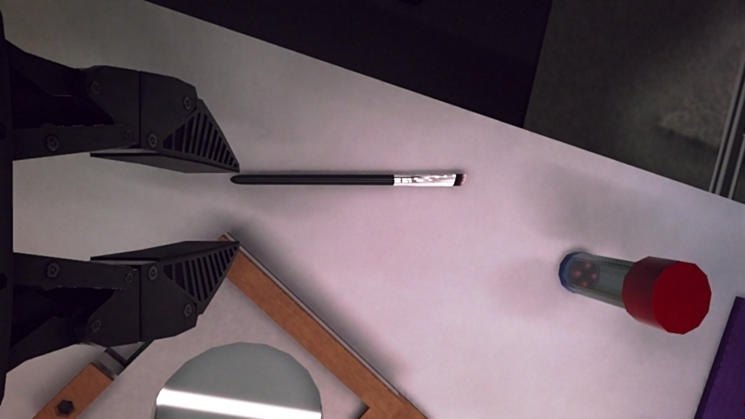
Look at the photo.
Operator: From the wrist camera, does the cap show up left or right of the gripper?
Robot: right
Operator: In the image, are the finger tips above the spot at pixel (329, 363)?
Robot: yes
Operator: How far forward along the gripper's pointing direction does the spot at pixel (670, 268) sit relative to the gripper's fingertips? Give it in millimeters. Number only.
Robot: 35
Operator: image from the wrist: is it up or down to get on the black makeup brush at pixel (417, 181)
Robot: up
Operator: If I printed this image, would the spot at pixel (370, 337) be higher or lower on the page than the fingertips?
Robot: lower
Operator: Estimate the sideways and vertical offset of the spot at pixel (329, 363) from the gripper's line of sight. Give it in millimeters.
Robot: right 50; down 91
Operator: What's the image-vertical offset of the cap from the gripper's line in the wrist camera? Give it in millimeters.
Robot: down 46
